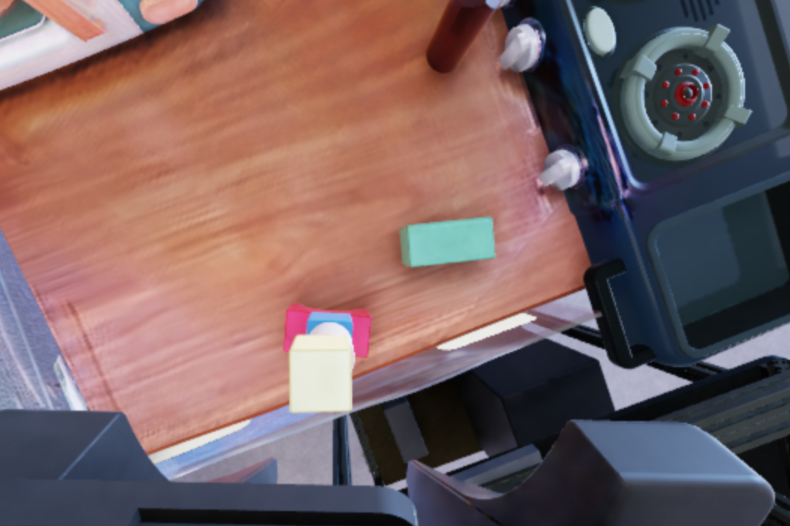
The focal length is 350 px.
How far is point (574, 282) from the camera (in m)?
0.289
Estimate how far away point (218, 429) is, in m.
0.287
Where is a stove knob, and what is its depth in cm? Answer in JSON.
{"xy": [513, 53], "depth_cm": 25.2}
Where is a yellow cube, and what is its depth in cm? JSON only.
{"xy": [309, 391], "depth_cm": 16.3}
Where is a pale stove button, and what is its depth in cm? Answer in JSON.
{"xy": [595, 32], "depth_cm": 22.9}
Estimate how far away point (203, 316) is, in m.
0.277
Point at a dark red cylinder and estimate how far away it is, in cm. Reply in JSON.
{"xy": [463, 2], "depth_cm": 20.1}
